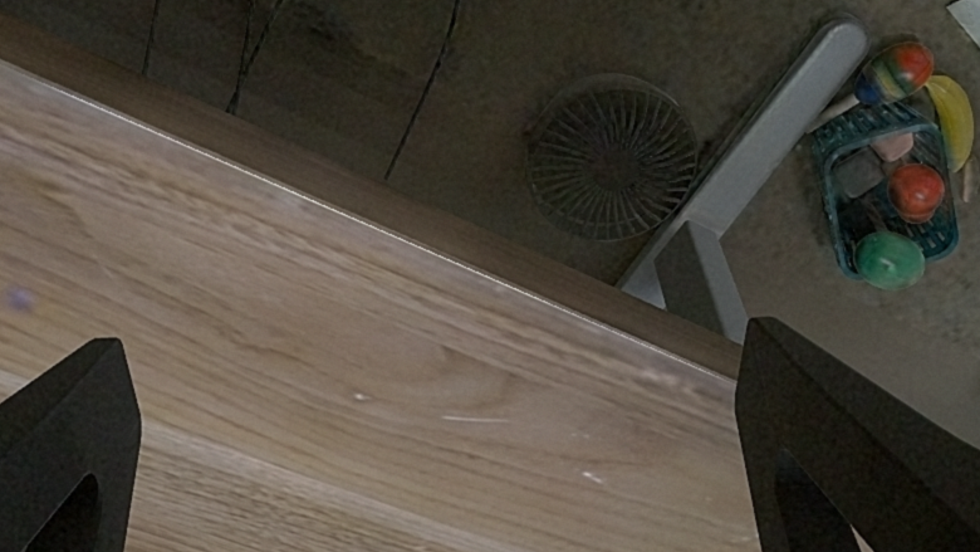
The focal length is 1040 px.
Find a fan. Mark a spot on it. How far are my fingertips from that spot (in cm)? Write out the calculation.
Where the fingertips would meet: at (439, 368), depth ≈ 11.9 cm
Fan: at (609, 126), depth ≈ 124.0 cm
Ahead = object depth - fingertip depth = 124.0 - 11.9 = 112.1 cm
Right of the fingertips ≈ 15.4 cm
Down from the fingertips ≈ -10.1 cm
Straight-line distance = √(ahead² + right² + down²) = √(112.1² + 15.4² + (-10.1)²) = 113.6 cm
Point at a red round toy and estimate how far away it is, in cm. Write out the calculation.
Location: (924, 184)
Edges: (915, 163), (915, 216)
Apparent size = 216 - 163 = 53 px
Physical size ≈ 6.3 cm
Depth = focal length · physical size / apparent size = 1040 · 6.3 / 53 = 123.6 cm
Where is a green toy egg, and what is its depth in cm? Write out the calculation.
Location: (901, 260)
Edges: (853, 260), (924, 260)
Apparent size = 924 - 853 = 71 px
Physical size ≈ 8.3 cm
Depth = focal length · physical size / apparent size = 1040 · 8.3 / 71 = 121.6 cm
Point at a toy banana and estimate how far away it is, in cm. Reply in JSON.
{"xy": [945, 94], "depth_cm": 125.8}
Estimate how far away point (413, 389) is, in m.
0.35
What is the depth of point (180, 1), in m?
1.19
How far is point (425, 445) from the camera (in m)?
0.37
